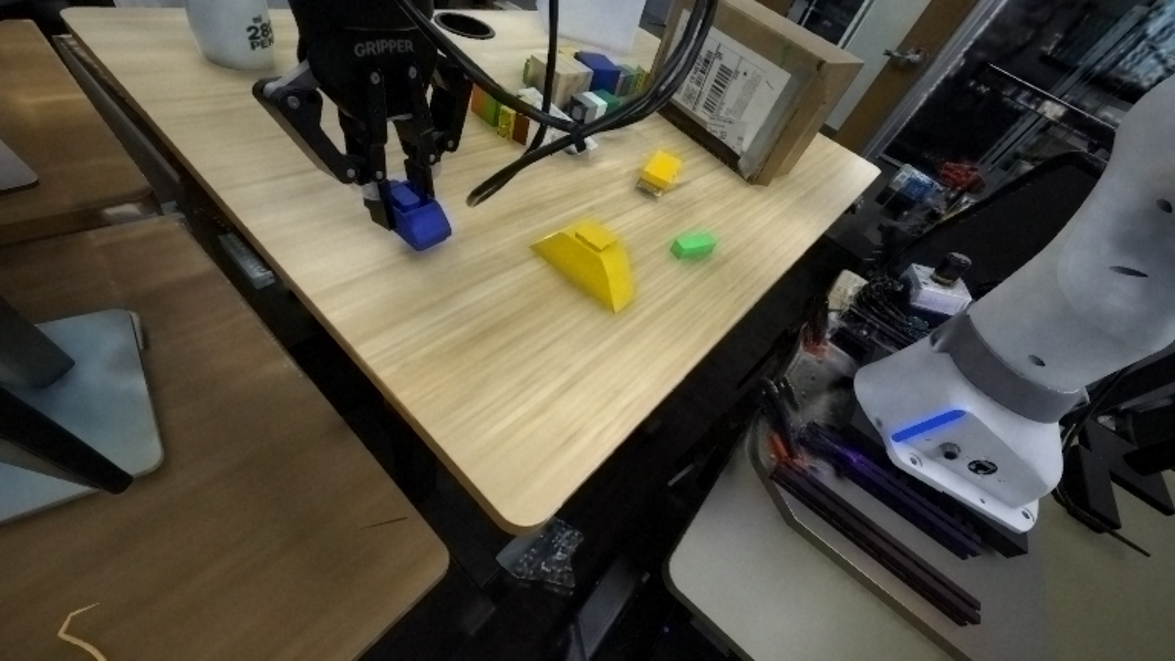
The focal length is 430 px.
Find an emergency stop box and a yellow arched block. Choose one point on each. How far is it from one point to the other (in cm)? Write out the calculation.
Emergency stop box: at (941, 297), depth ≈ 66.5 cm
Yellow arched block: at (583, 244), depth ≈ 34.9 cm
Gap in the image plane ≈ 55.0 cm
Depth gap = 66.5 - 34.9 = 31.6 cm
Distance = √(gap in the image plane² + depth gap²) = √(55.0² + 31.6²) = 63.4 cm
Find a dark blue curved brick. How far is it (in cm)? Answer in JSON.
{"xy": [421, 222], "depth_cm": 31.2}
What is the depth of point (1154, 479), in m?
0.63
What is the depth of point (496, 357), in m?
0.31
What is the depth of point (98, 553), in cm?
34.7
